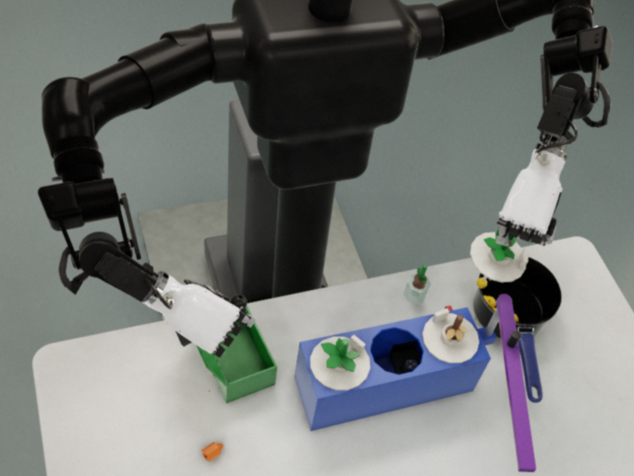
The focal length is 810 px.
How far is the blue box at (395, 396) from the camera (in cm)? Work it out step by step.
True span ≈ 39.3 cm
Edge pixels: (303, 407), (523, 382)
Span in pixels = √((523 - 303)² + (407 - 382)²) = 221 px
Distance = focal length × true span / span in pixels = 810 × 39.3 / 221 = 144.0 cm
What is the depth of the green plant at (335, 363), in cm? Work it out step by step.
True span ≈ 10.4 cm
Edge pixels: (310, 365), (369, 361)
Span in pixels = √((369 - 310)² + (365 - 361)²) = 59 px
Distance = focal length × true span / span in pixels = 810 × 10.4 / 59 = 142.8 cm
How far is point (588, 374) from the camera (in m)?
1.644
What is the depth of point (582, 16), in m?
1.336
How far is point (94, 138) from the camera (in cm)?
121.0
